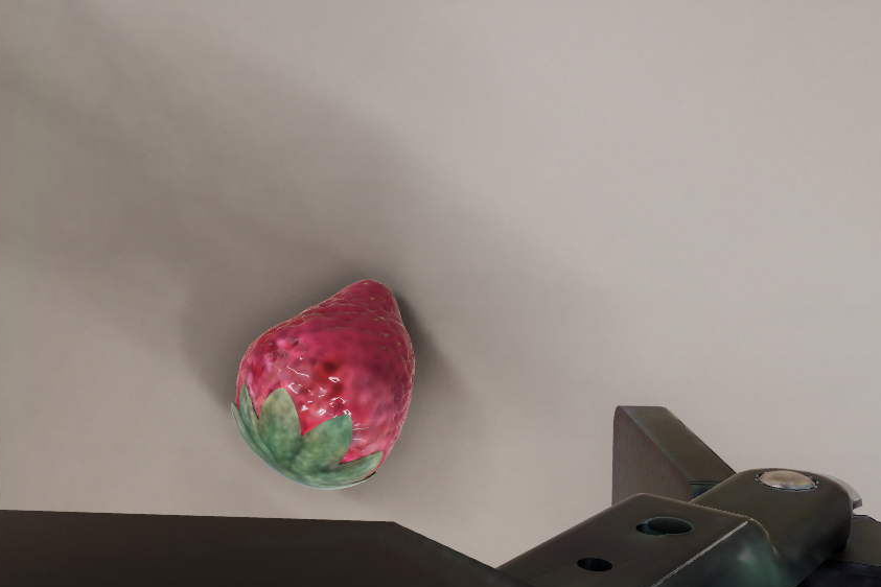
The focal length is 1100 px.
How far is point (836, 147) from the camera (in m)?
0.203
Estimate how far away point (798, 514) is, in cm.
9.8
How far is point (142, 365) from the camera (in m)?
0.212
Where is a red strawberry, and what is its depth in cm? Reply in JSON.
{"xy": [351, 380], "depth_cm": 18.0}
